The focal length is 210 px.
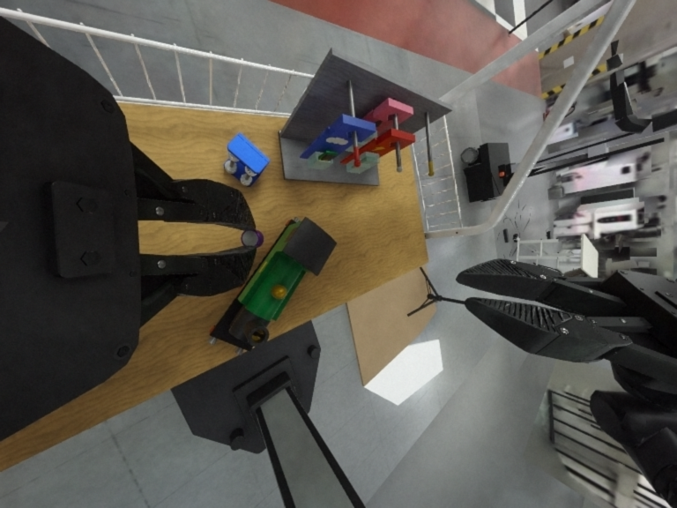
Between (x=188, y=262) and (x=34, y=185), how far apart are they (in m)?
0.062

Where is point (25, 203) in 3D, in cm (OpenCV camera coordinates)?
(-6.2, -1.0, 4.1)

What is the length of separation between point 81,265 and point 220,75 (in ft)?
4.886

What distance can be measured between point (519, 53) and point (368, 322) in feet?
4.987

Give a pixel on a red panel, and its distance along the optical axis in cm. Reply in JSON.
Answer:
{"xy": [375, 147], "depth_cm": 25.3}

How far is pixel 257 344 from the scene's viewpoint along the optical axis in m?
0.182

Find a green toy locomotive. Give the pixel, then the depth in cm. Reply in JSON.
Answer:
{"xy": [280, 275], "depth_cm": 21.8}

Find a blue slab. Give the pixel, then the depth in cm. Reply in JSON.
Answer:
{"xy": [326, 141], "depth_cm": 22.4}

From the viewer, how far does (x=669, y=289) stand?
167 millimetres

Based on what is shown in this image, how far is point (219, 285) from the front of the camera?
4.87 inches

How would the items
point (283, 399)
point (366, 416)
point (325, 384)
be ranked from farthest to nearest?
point (366, 416)
point (325, 384)
point (283, 399)

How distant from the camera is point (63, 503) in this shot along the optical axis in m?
0.780

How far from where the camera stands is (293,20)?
1.287 meters

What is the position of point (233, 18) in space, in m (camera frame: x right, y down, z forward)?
(-0.565, -1.266, 1.101)

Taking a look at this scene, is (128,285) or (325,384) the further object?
(325,384)

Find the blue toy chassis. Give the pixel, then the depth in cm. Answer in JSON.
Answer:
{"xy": [248, 165], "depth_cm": 21.7}

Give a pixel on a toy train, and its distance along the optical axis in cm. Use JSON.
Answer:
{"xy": [220, 334], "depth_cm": 22.0}

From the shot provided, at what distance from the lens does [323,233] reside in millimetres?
224

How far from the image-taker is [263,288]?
0.214 meters

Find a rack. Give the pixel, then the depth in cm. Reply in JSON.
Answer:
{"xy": [586, 60], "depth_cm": 24.5}

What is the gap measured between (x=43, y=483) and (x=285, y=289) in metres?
1.419

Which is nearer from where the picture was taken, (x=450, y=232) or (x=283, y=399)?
(x=450, y=232)

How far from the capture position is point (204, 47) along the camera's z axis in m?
1.031
